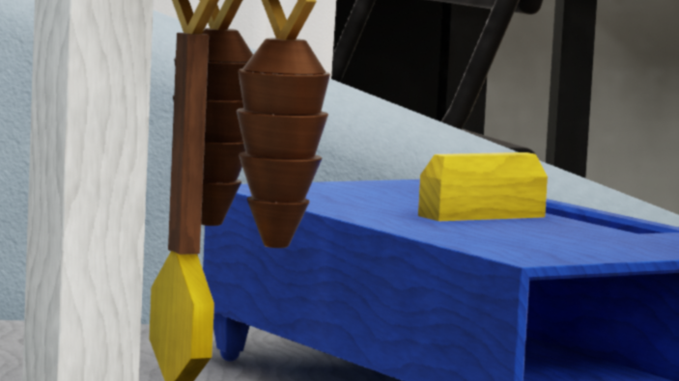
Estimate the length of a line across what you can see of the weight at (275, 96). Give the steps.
Physical size ≈ 2.0 cm
Edges: (242, 96), (324, 98)
Size in the image = √((324 - 242)² + (98 - 96)²) = 82 px
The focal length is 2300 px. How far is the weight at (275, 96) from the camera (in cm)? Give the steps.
Depth = focal length × physical size / size in the image = 2300 × 2.0 / 82 = 56.1 cm
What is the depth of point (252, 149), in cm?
56.8
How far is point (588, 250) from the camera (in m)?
0.681
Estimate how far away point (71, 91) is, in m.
0.557
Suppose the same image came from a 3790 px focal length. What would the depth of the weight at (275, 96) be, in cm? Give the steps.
Depth = focal length × physical size / size in the image = 3790 × 2.0 / 82 = 92.4 cm
